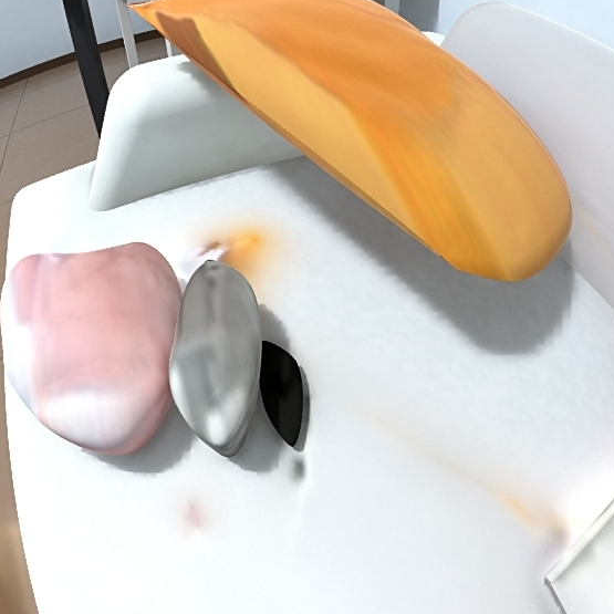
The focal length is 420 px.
Q: Tell me the distance between the camera and the point at (x=299, y=110).
(A) 0.169 meters
(B) 0.348 meters
A: B
Q: Can you tell how much farther the camera is from the point at (x=100, y=121) than from the point at (x=103, y=364)?
(A) 0.117 meters
(B) 0.199 meters
(C) 0.340 meters
(D) 0.579 meters
A: D
Q: Along the viewing direction, how far away is the orange cushion at (x=446, y=141)?
(A) 0.114 meters
(B) 0.191 meters
(C) 0.542 meters
(D) 0.322 meters
A: D
Q: is the point at (x=427, y=81) further away than 0.6 meters from cam
(A) No
(B) Yes
A: A
